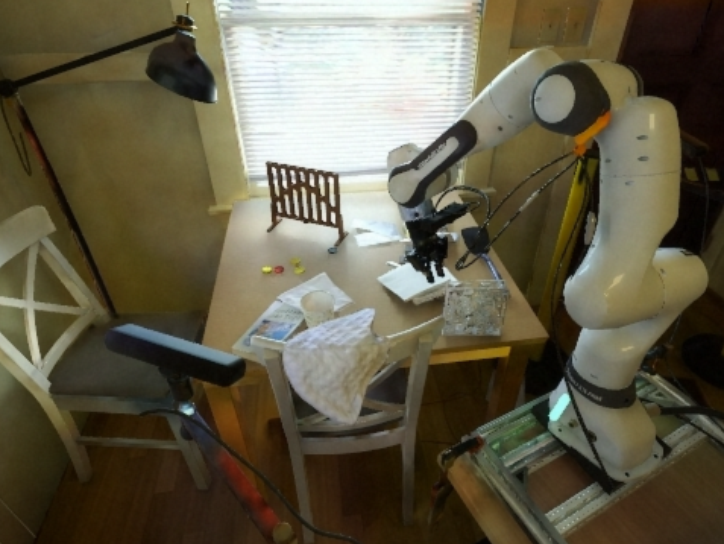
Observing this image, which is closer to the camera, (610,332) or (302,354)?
(610,332)

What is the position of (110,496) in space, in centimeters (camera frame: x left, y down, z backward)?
(87.6, 78.5, -164.8)

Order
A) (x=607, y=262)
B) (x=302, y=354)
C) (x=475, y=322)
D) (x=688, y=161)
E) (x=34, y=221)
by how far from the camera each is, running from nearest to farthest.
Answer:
(x=607, y=262)
(x=302, y=354)
(x=475, y=322)
(x=34, y=221)
(x=688, y=161)

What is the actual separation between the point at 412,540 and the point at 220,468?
3.944 ft

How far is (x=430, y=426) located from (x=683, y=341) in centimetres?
137.5

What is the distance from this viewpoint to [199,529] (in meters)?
1.543

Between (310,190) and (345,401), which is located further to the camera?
(310,190)

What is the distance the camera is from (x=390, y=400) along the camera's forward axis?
1.324 metres

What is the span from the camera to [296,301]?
1275 millimetres

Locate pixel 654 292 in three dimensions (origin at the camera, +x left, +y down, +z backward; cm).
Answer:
(-45.8, 3.2, -68.7)

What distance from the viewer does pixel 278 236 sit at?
1.615 meters

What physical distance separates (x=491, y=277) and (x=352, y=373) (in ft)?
2.117

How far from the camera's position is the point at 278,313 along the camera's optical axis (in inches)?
48.80

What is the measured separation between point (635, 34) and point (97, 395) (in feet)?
7.362

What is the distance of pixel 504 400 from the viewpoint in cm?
135.8

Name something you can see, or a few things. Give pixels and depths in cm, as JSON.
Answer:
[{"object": "brown rack", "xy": [337, 186], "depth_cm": 146.3}, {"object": "white napkin holder", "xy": [477, 330], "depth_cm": 118.0}, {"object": "white chair", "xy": [387, 397], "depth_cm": 133.2}, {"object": "white cloth", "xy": [336, 365], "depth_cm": 93.9}]

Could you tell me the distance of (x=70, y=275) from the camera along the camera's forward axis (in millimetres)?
1562

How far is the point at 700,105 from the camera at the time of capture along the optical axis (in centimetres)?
187.7
